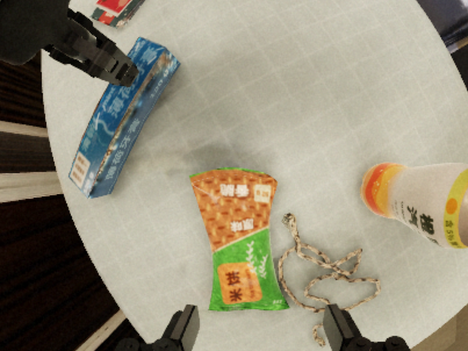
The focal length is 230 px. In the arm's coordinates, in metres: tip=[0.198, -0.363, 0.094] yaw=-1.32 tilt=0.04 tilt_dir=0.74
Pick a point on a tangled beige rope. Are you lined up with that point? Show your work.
Tangled beige rope: at (293, 228)
Where the gripper would land: (262, 255)
Offset right in the image ≈ 0.037 m
Offset up in the image ≈ 0.024 m
Image right, in the arm's axes = (cos(yaw), sin(yaw)) = (cos(-1.32), sin(-1.32)) = (0.248, -0.969)
Image up, in the arm's axes = (-sin(yaw), cos(yaw)) = (0.969, 0.248)
Move = offset right * image right + offset up * image up = 0.037 * (0.248, -0.969) + 0.024 * (0.969, 0.248) = (0.032, -0.030) m
Target = tip + move = (0.198, -0.363) + (0.032, -0.030) = (0.230, -0.393) m
Length of the move = sqrt(0.032^2 + (-0.030)^2) = 0.044 m
Lined up (within 0.02 m)? 0.044 >= 0.02, so no
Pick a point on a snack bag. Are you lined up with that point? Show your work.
Snack bag: at (245, 243)
Where the gripper would land: (262, 255)
Offset right in the image ≈ -0.017 m
Offset up in the image ≈ 0.017 m
Image right, in the arm's axes = (cos(yaw), sin(yaw)) = (cos(-1.32), sin(-1.32)) = (0.248, -0.969)
Image up, in the arm's axes = (-sin(yaw), cos(yaw)) = (0.969, 0.248)
Move = offset right * image right + offset up * image up = -0.017 * (0.248, -0.969) + 0.017 * (0.969, 0.248) = (0.012, 0.021) m
Target = tip + move = (0.198, -0.363) + (0.012, 0.021) = (0.210, -0.342) m
Length of the move = sqrt(0.012^2 + 0.021^2) = 0.024 m
Lined up (within 0.02 m)? 0.024 >= 0.02, so no
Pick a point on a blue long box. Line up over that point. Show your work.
Blue long box: at (99, 160)
Where the gripper would land: (262, 255)
Offset right in the image ≈ -0.193 m
Offset up in the image ≈ 0.103 m
Image right, in the arm's axes = (cos(yaw), sin(yaw)) = (cos(-1.32), sin(-1.32)) = (0.248, -0.969)
Image up, in the arm's axes = (-sin(yaw), cos(yaw)) = (0.969, 0.248)
Move = offset right * image right + offset up * image up = -0.193 * (0.248, -0.969) + 0.103 * (0.969, 0.248) = (0.052, 0.213) m
Target = tip + move = (0.198, -0.363) + (0.052, 0.213) = (0.250, -0.150) m
Length of the move = sqrt(0.052^2 + 0.213^2) = 0.219 m
Lined up before the move (within 0.02 m)? 0.219 >= 0.02, so no
